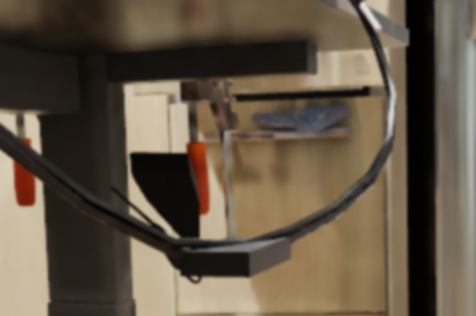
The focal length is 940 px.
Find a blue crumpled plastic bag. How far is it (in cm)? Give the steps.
Pixel: (307, 123)
Endpoints: (262, 125), (346, 116)
Size in the image = sqrt((346 - 262)^2 + (125 - 116)^2) = 84 px
Actual size ≈ 11.6 cm
Depth = focal length * actual size / size in the image = 940 * 11.6 / 84 = 129.8 cm
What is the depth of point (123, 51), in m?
0.89
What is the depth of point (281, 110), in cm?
131.2
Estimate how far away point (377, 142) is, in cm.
130.2
